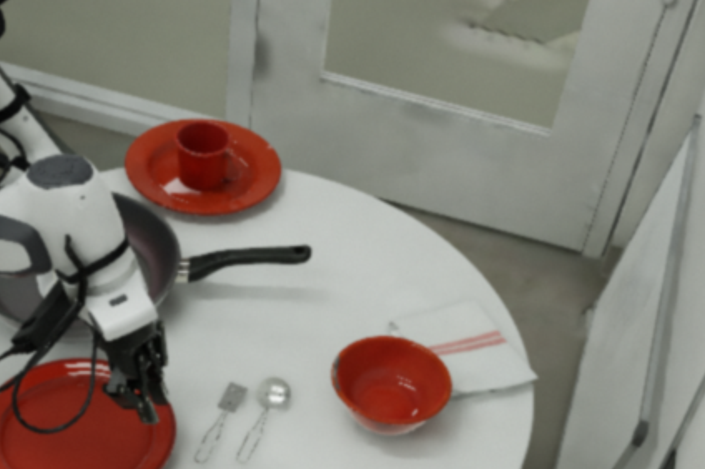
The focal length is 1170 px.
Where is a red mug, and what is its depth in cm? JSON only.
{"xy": [195, 138], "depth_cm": 194.5}
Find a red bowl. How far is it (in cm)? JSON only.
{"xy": [371, 373], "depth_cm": 168.0}
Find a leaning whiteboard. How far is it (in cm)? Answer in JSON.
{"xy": [591, 463], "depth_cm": 218.2}
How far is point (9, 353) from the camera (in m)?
1.352
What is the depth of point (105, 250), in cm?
128.9
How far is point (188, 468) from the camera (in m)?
1.545
